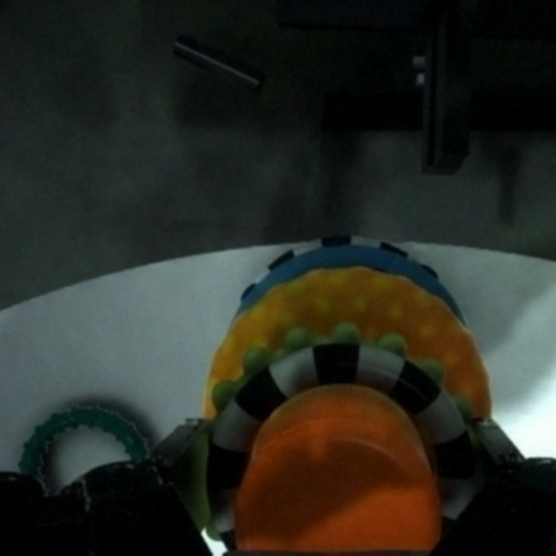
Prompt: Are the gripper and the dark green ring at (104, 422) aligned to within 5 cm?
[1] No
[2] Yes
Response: 1

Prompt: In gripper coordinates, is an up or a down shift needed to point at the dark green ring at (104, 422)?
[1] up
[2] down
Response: 2

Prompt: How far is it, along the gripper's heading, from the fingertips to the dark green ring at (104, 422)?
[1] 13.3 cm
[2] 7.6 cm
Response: 1

